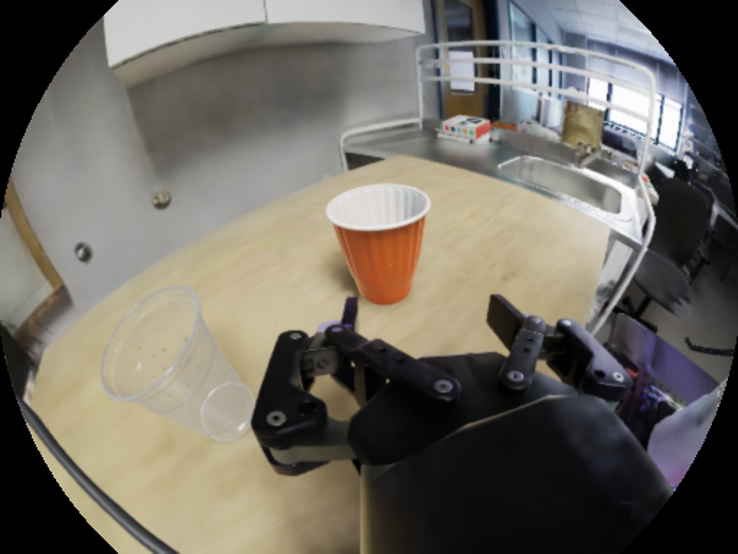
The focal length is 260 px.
object length the orange cup seen at <368, 235>:
0.120 m
the orange cup seen at <368, 235> - width:
0.084 m
the orange cup seen at <368, 235> z distance from camera:
0.210 m
